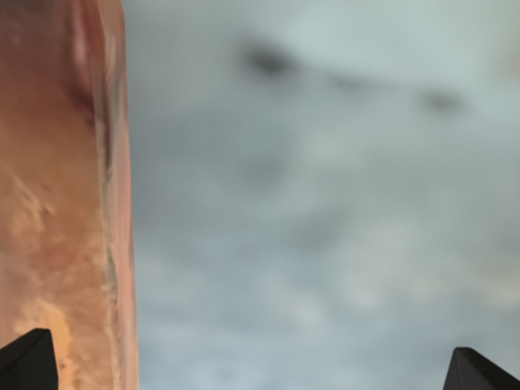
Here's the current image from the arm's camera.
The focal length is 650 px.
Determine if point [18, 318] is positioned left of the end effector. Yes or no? Yes.
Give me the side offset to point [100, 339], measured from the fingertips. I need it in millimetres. My estimate is 47 millimetres to the left.
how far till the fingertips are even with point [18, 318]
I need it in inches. That'd be 2.5 inches.
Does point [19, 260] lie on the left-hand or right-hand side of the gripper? Left, judging by the image.
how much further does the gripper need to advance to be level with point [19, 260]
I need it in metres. It's 0.062 metres.
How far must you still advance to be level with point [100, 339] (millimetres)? Estimated 65 millimetres.
